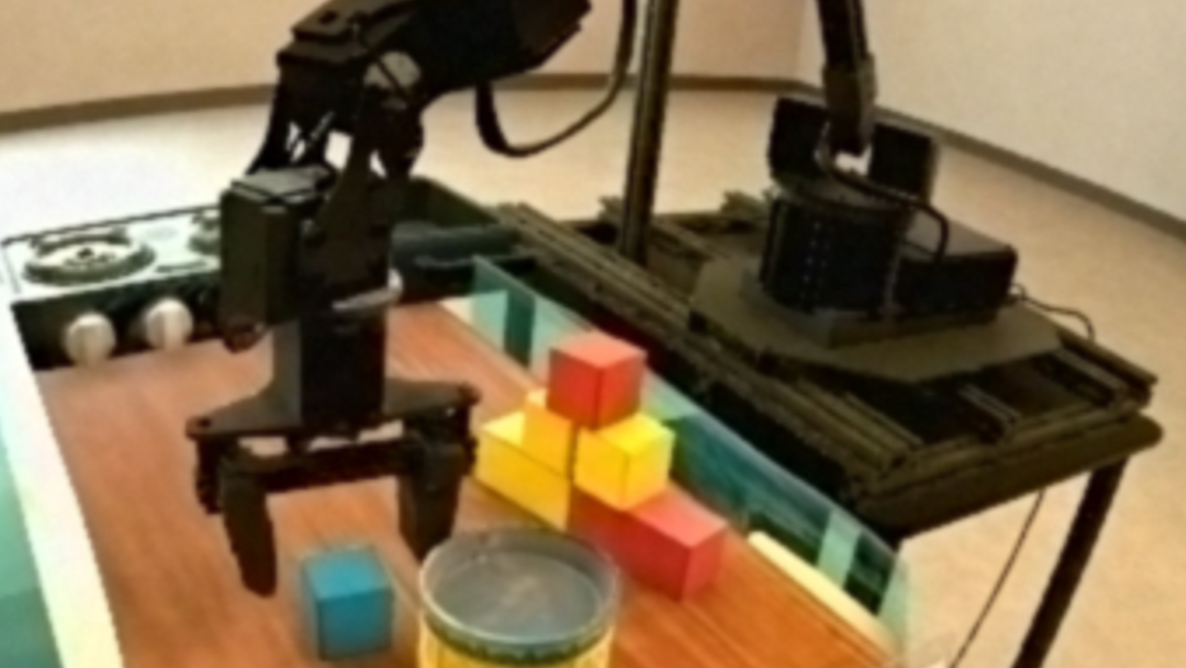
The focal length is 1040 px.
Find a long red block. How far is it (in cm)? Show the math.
Location: (694, 547)
Opposite edges: (577, 490), (717, 570)
Apparent size = √((717 - 577)² + (570 - 490)²) = 161 px
Physical size ≈ 6.9 cm
Distance = focal length × physical size / apparent size = 1040 × 6.9 / 161 = 44.6 cm
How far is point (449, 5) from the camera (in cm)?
28.6
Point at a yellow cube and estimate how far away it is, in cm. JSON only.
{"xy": [641, 445], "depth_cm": 41.7}
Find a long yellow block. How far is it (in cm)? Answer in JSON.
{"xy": [516, 480], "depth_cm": 47.6}
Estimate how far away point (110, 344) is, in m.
0.57
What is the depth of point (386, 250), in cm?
30.0
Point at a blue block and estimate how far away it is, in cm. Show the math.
Location: (355, 596)
Opposite edges: (338, 549), (357, 653)
Apparent size = √((357 - 338)² + (653 - 549)²) = 106 px
Physical size ≈ 4.0 cm
Distance = focal length × physical size / apparent size = 1040 × 4.0 / 106 = 39.2 cm
